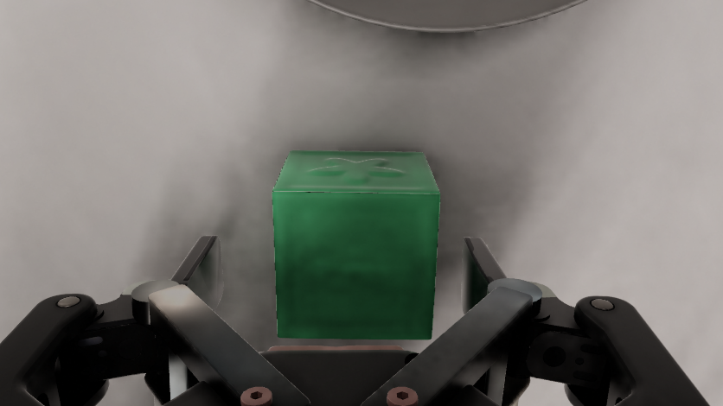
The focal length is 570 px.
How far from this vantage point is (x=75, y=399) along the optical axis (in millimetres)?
142

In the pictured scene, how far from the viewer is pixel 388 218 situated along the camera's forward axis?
7.32 inches

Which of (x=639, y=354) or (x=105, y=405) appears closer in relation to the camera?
(x=639, y=354)

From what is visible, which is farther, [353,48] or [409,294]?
[353,48]

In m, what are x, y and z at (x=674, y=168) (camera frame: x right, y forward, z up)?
(0.128, 0.236, 0.014)

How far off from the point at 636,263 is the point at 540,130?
0.075 m

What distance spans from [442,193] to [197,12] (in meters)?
0.119

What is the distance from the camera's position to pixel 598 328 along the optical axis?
0.132 meters

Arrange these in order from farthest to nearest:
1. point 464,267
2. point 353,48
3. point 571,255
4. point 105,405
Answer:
point 105,405 > point 571,255 > point 353,48 > point 464,267

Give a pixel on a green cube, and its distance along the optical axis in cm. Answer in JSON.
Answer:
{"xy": [368, 270], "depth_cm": 19.2}

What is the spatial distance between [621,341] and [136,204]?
0.636 feet

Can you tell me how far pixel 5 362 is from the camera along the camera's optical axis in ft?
0.385

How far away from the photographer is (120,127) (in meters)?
0.231

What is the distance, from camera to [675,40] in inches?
8.64

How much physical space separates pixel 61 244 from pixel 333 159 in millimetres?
128

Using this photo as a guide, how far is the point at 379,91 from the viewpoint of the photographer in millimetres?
226

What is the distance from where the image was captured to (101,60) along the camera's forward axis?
0.730ft

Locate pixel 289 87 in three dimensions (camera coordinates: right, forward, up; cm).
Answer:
(-2.8, 22.6, 4.5)
